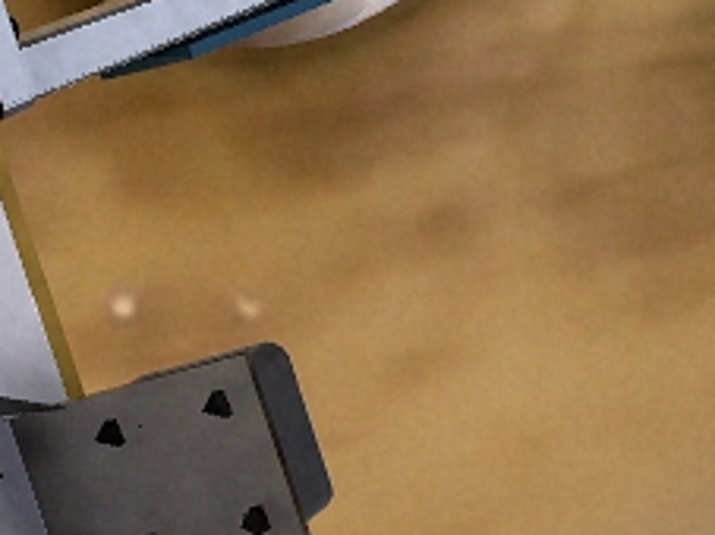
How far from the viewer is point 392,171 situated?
3.846 ft

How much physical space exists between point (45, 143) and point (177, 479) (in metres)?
0.39

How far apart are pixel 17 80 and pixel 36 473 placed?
0.06 meters

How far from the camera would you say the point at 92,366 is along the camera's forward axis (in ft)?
3.82

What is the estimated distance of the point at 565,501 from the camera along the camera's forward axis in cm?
115.7

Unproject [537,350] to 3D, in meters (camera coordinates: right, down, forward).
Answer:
(0.035, 0.016, 1.164)

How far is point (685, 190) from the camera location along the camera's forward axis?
1.17m

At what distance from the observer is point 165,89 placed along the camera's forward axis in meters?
1.18

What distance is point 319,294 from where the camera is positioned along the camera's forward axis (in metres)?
1.17

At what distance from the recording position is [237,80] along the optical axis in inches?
46.33

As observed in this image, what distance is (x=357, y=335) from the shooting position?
45.86 inches

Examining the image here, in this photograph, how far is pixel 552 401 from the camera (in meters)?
1.16

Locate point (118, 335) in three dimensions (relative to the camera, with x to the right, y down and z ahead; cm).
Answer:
(-4.6, 1.3, 116.6)

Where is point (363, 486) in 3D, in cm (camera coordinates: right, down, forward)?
(0.1, 4.2, 115.8)
